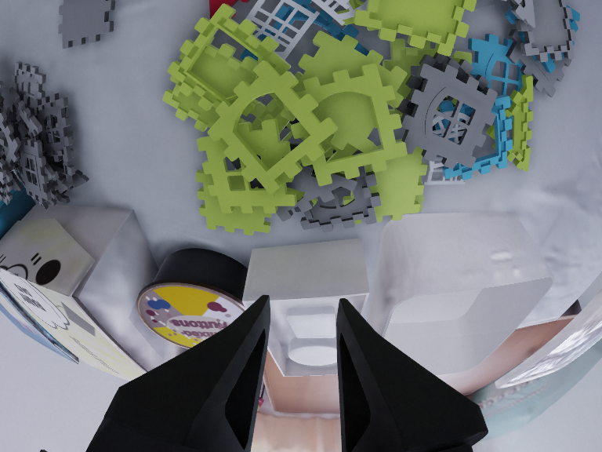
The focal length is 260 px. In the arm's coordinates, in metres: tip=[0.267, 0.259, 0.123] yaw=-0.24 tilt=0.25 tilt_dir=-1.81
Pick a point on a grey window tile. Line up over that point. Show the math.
Grey window tile: pixel (444, 83)
Spot straight below the gripper: (308, 211)
Offset right in the image ≈ 0.066 m
Offset up in the image ≈ 0.086 m
Image right, in the arm's axes = (cos(yaw), sin(yaw)) = (cos(-0.24), sin(-0.24)) = (0.971, -0.238)
Image up, in the arm's axes = (-sin(yaw), cos(yaw)) = (0.238, 0.971)
Move = offset right · image right + offset up · image up = 0.066 · (0.971, -0.238) + 0.086 · (0.238, 0.971) = (0.085, 0.068) m
New position = tip + move = (0.267, 0.259) + (0.085, 0.068) = (0.352, 0.327) m
Length of the move = √(0.085² + 0.068²) = 0.109 m
Lined up already (within 0.02 m)? 0.109 ≥ 0.02, so no
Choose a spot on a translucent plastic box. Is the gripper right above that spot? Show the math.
Translucent plastic box: pixel (456, 270)
Spot straight below the gripper: (308, 211)
Offset right in the image ≈ 0.097 m
Offset up in the image ≈ -0.016 m
Image right, in the arm's axes = (cos(yaw), sin(yaw)) = (cos(-0.24), sin(-0.24)) = (0.971, -0.238)
Image up, in the arm's axes = (-sin(yaw), cos(yaw)) = (0.238, 0.971)
Move = offset right · image right + offset up · image up = 0.097 · (0.971, -0.238) + (-0.016) · (0.238, 0.971) = (0.090, -0.039) m
New position = tip + move = (0.267, 0.259) + (0.090, -0.039) = (0.357, 0.220) m
Length of the move = √(0.090² + (-0.039)²) = 0.098 m
Lined up (within 0.02 m)? 0.098 ≥ 0.02, so no
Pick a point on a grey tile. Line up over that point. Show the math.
Grey tile: pixel (52, 150)
Spot straight below the gripper: (308, 211)
Offset right in the image ≈ -0.204 m
Offset up in the image ≈ 0.056 m
Image right, in the arm's axes = (cos(yaw), sin(yaw)) = (cos(-0.24), sin(-0.24)) = (0.971, -0.238)
Image up, in the arm's axes = (-sin(yaw), cos(yaw)) = (0.238, 0.971)
Move = offset right · image right + offset up · image up = -0.204 · (0.971, -0.238) + 0.056 · (0.238, 0.971) = (-0.185, 0.103) m
New position = tip + move = (0.267, 0.259) + (-0.185, 0.103) = (0.082, 0.362) m
Length of the move = √((-0.185)² + 0.103²) = 0.212 m
Lined up already (within 0.02 m)? 0.212 ≥ 0.02, so no
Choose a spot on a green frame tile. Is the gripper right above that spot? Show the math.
Green frame tile: pixel (259, 88)
Spot straight below the gripper: (308, 211)
Offset right in the image ≈ -0.025 m
Offset up in the image ≈ 0.076 m
Image right, in the arm's axes = (cos(yaw), sin(yaw)) = (cos(-0.24), sin(-0.24)) = (0.971, -0.238)
Image up, in the arm's axes = (-sin(yaw), cos(yaw)) = (0.238, 0.971)
Move = offset right · image right + offset up · image up = -0.025 · (0.971, -0.238) + 0.076 · (0.238, 0.971) = (-0.006, 0.080) m
New position = tip + move = (0.267, 0.259) + (-0.006, 0.080) = (0.261, 0.339) m
Length of the move = √((-0.006)² + 0.080²) = 0.080 m
Lined up (within 0.02 m)? 0.080 ≥ 0.02, so no
